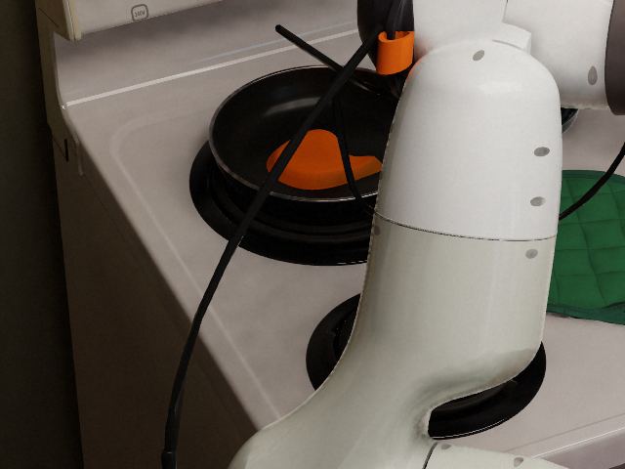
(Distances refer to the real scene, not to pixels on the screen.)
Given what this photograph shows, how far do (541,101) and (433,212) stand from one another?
0.298 feet

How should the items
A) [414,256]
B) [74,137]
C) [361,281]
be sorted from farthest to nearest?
1. [74,137]
2. [361,281]
3. [414,256]

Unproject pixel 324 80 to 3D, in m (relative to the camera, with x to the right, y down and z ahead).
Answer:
(0.011, -0.140, 2.200)

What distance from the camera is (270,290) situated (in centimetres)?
202.0

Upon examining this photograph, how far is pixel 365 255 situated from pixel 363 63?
0.949ft

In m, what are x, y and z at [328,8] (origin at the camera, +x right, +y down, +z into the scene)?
(0.015, -0.213, 2.282)

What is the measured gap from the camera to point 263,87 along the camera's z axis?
218.5 cm

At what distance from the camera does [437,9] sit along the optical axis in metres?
1.47

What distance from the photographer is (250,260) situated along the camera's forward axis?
2052mm

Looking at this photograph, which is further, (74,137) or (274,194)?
(74,137)

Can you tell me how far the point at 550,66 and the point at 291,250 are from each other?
0.62 meters

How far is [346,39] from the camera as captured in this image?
2.30 metres

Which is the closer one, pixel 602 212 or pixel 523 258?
pixel 523 258

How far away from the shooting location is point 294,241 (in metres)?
2.06

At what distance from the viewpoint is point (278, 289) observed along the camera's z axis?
2.02 metres

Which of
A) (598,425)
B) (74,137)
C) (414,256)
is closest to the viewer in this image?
(414,256)

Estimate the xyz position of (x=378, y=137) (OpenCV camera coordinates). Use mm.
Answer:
(59, -87, 2165)

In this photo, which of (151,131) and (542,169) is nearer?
(542,169)

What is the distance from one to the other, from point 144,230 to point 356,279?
7.60 inches

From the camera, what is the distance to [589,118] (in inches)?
86.88

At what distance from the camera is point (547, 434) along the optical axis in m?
1.88

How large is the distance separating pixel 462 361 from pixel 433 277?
5.2 cm

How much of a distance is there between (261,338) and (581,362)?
0.26 m
